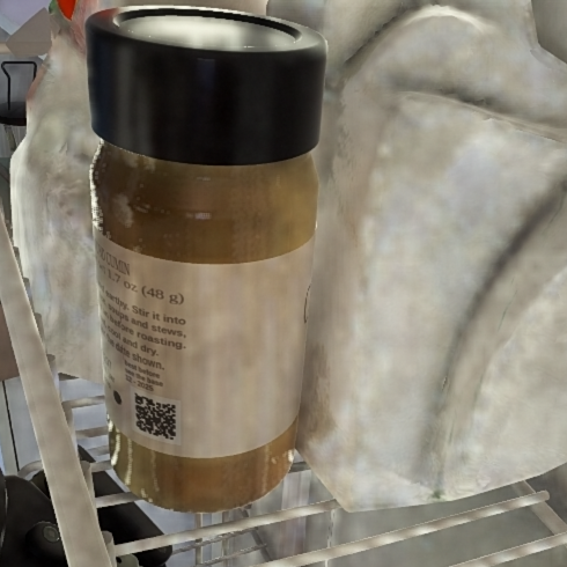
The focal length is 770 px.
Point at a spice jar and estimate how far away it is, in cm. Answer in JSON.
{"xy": [188, 337], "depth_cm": 14.8}
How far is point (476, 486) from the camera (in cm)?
17.1
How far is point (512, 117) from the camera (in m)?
0.15
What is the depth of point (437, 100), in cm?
14.8
